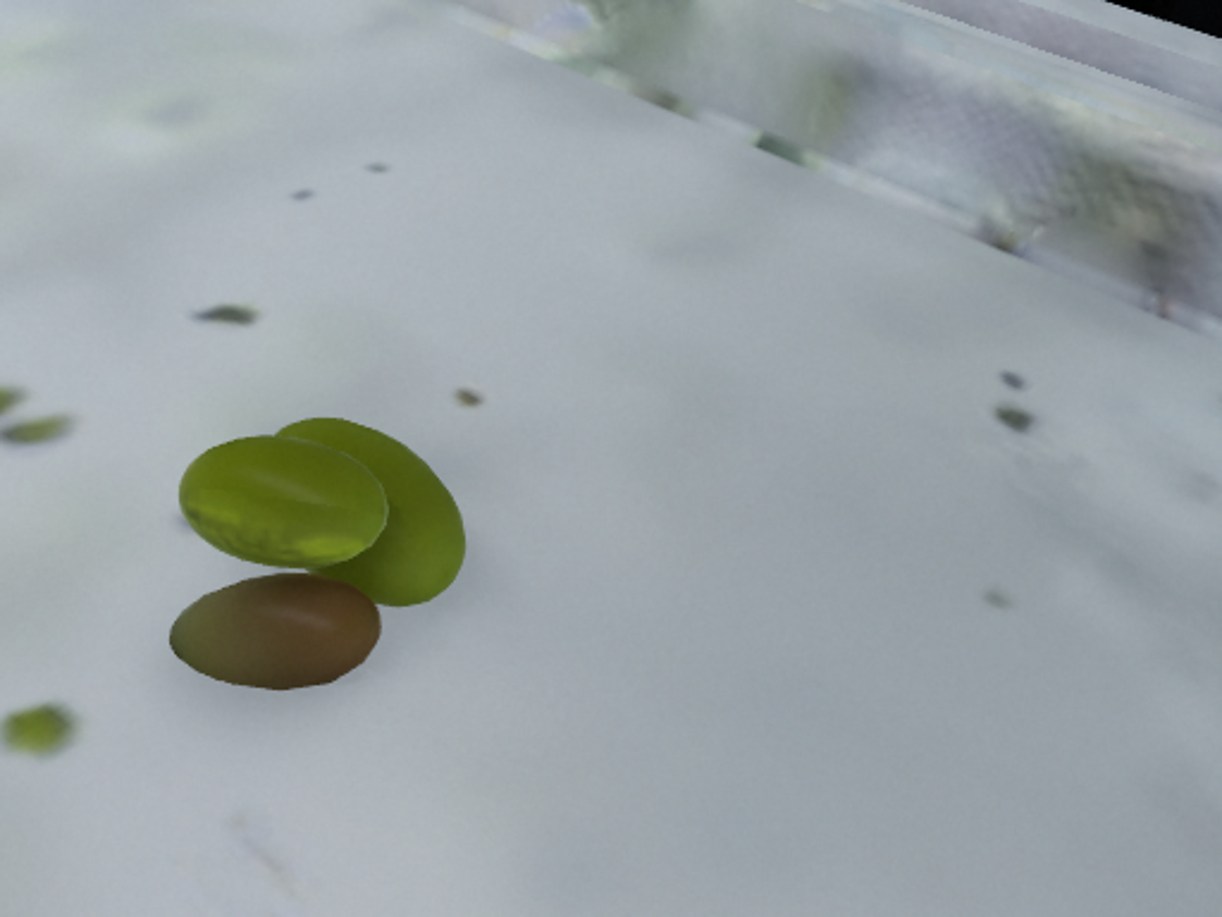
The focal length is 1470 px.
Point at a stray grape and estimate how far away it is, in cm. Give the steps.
Pixel: (318, 622)
Endpoints: (170, 631), (381, 631)
Span in the image = 381 - 170 = 211 px
Real span: about 2.6 cm
Depth = focal length * real span / span in the image = 1470 * 2.6 / 211 = 18.1 cm
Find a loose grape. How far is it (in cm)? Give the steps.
Pixel: (328, 497)
Endpoints: (179, 501), (386, 501)
Span in the image = 386 - 179 = 207 px
Real span: about 2.4 cm
Depth = focal length * real span / span in the image = 1470 * 2.4 / 207 = 17.0 cm
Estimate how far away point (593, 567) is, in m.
0.194
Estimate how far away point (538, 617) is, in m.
0.186
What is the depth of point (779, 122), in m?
0.284
